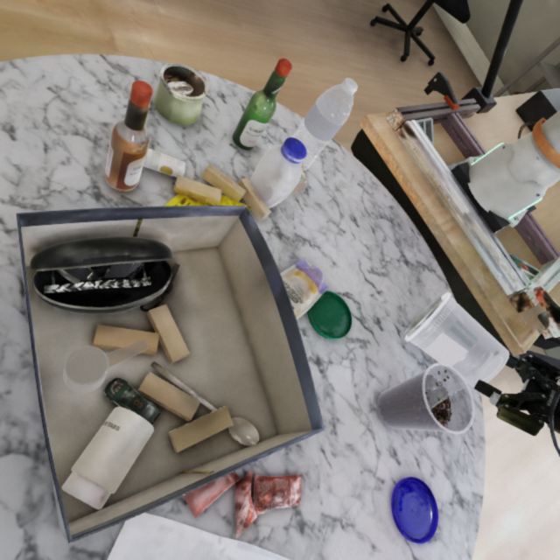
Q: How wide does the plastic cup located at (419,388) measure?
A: ~94 millimetres
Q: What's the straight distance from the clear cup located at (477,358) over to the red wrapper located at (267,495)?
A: ~398 millimetres
